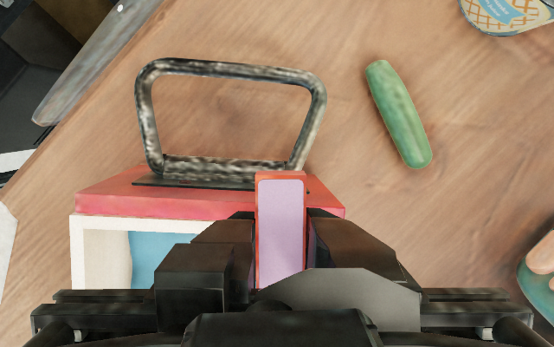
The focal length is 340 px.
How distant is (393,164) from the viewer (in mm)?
230

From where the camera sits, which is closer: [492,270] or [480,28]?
[480,28]

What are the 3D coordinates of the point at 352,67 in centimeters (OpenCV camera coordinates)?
(4.8, -6.8, 21.9)

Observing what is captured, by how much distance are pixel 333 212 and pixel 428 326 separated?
7.9cm

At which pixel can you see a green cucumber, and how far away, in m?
(403,134), 0.209 m

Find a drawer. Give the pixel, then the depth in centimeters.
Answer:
[194, 207], 14.3 centimeters

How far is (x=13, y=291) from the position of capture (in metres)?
0.23

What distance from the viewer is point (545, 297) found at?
8.07 inches

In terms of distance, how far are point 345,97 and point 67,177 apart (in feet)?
0.62

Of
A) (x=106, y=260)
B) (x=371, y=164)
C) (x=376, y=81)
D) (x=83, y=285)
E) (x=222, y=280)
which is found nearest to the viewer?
(x=222, y=280)

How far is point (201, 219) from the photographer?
14.4 cm

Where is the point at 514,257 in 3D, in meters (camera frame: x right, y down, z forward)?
(0.170, 0.060, 0.245)

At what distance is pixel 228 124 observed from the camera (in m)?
0.22

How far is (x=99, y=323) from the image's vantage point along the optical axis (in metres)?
0.07

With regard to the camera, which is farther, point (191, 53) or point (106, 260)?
point (191, 53)

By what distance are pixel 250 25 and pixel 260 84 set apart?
36 millimetres

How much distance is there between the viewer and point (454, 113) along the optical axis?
0.743 ft

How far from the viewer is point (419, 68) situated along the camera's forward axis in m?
0.22

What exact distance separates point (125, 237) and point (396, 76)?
0.18 metres
